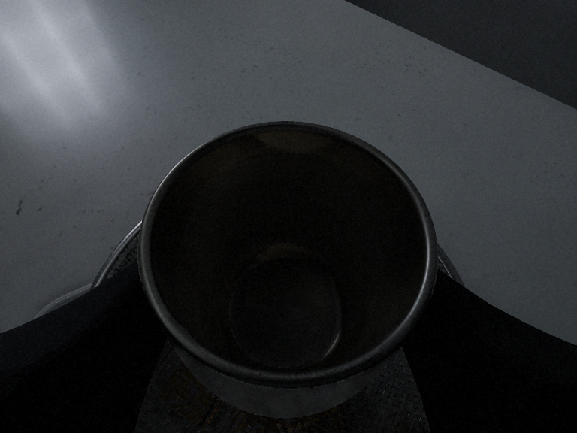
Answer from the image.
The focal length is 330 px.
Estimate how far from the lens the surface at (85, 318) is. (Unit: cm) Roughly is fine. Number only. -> 7
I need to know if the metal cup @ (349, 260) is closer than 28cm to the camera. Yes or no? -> Yes.
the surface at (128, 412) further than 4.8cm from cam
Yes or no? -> Yes.
